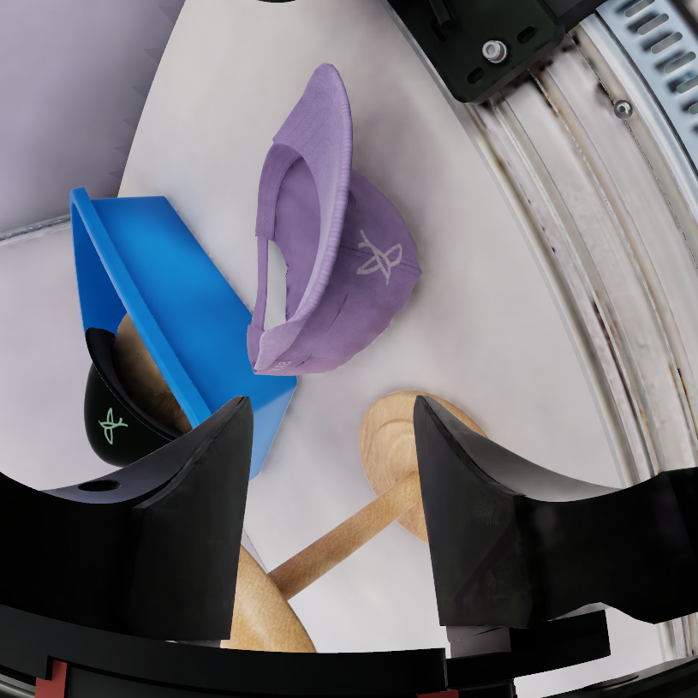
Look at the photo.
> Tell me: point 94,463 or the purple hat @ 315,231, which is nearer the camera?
purple hat @ 315,231
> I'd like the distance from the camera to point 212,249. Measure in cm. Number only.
51.1
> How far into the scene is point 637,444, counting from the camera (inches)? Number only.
8.8
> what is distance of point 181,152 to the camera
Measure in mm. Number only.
499
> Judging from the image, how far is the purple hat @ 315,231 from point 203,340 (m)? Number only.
0.157
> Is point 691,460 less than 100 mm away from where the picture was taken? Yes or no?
No
